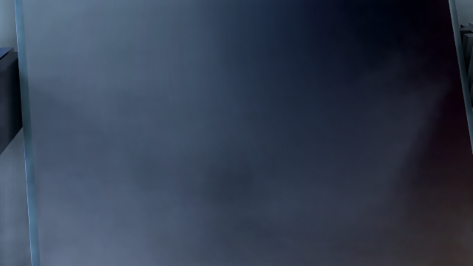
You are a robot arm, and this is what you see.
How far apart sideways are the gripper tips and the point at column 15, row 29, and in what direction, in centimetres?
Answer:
left 5.1
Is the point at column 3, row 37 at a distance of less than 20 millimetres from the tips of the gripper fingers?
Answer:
no
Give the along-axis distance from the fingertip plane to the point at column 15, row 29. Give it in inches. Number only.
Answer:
0.8
